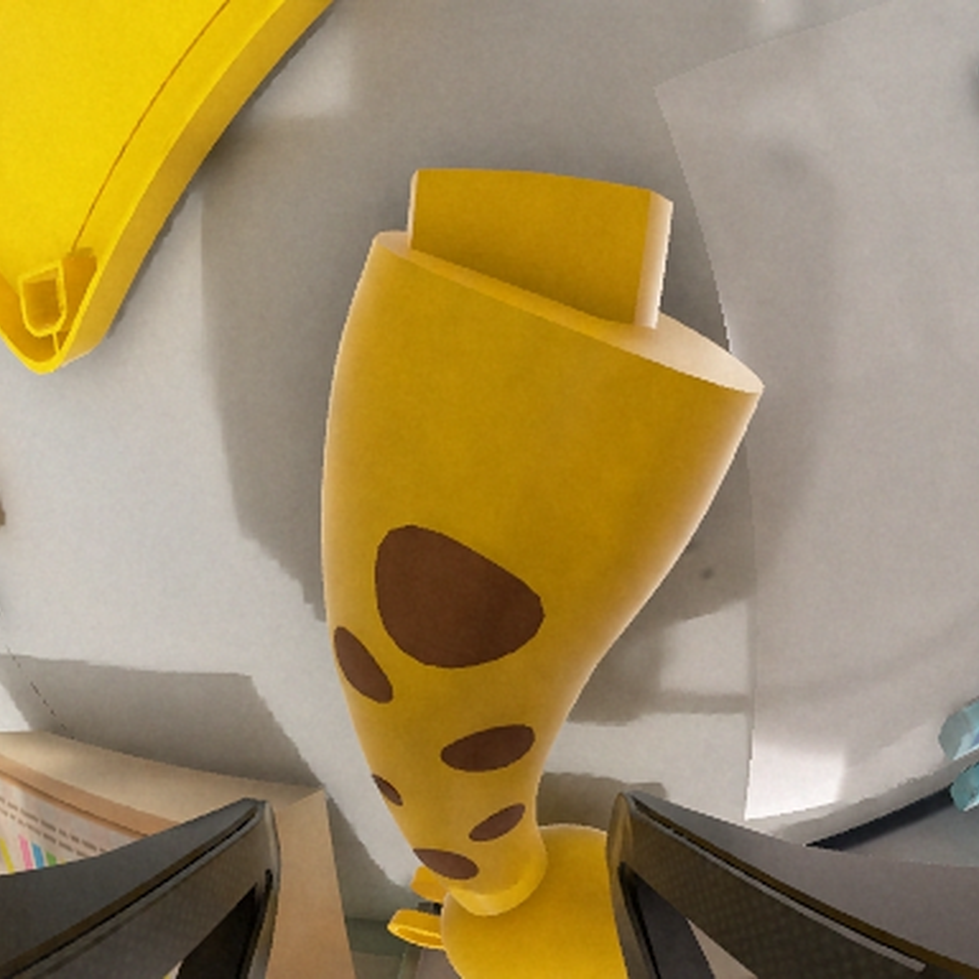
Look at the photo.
<question>How far are you from the spot at pixel (34, 274)? Measure from the fingertips. Report lengths in mm.</question>
<answer>127</answer>
<question>which way to nudge the arm for the spot at pixel (49, 363), left or right</question>
<answer>left</answer>
<question>If the hand keeps moving straight where it points, how far until the fingertips are level with the spot at pixel (49, 363), in mm?</question>
<answer>16</answer>
<question>To line the tool tip up with the spot at pixel (49, 363), do you move up or down in the image?</question>
<answer>up</answer>
